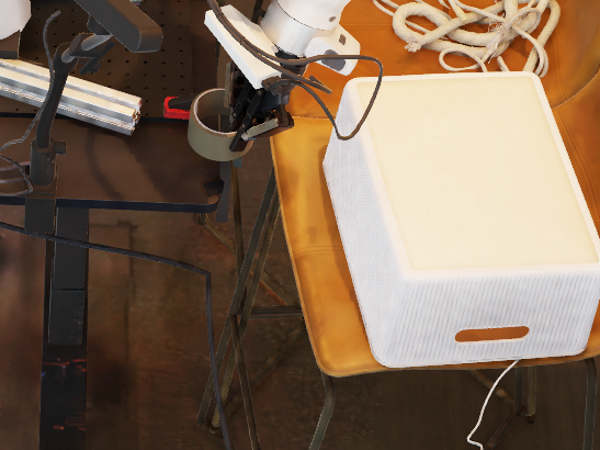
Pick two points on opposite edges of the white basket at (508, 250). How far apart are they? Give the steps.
Actual size: about 40.2 cm
Edge pixels: (451, 73), (473, 362)
Size in the image = sqrt((473 - 451)^2 + (362 - 73)^2) = 290 px
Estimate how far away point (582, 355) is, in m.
3.037
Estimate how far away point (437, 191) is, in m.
2.989
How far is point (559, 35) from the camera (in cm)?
342.7
